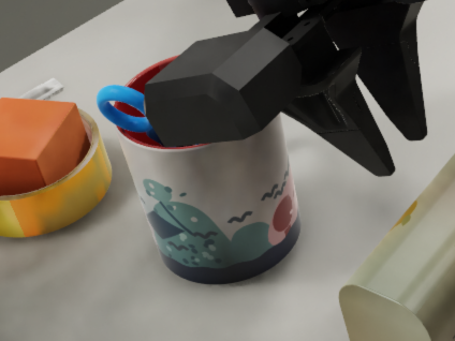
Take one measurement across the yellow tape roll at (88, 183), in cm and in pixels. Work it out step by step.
Actual span ≈ 7.3 cm
Edge pixels: (16, 236), (102, 140)
Span in the image = √((102 − 16)² + (236 − 140)²) = 129 px
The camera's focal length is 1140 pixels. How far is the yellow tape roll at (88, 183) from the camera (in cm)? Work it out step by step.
Depth = focal length × actual span / span in the image = 1140 × 7.3 / 129 = 64.5 cm
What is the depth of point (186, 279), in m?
0.61
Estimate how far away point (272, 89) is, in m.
0.44
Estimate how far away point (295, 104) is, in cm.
51.0
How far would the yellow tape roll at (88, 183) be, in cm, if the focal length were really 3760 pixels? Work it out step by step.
Depth = focal length × actual span / span in the image = 3760 × 7.3 / 129 = 212.8 cm
